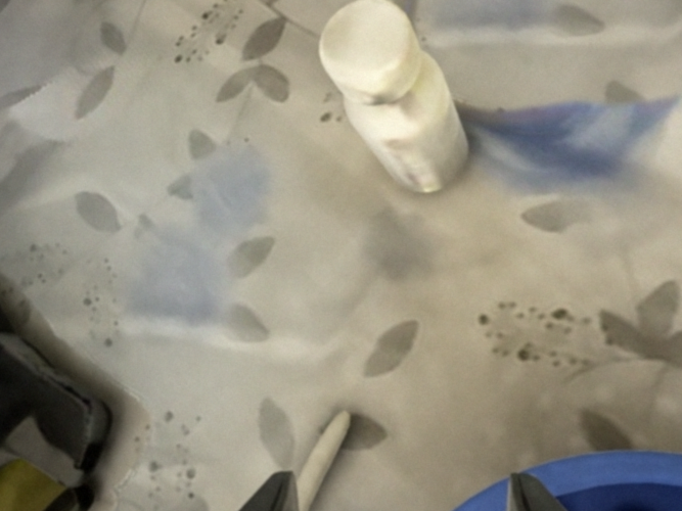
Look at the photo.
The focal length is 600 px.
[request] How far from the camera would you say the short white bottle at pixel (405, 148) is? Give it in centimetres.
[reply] 22.4
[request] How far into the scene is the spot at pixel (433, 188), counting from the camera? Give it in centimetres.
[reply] 26.9
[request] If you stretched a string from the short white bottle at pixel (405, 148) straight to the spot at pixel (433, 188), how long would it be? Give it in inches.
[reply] 1.9
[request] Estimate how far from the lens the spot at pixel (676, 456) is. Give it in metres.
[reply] 0.139
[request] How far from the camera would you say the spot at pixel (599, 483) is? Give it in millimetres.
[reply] 143
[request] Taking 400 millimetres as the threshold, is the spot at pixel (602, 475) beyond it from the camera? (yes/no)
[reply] No
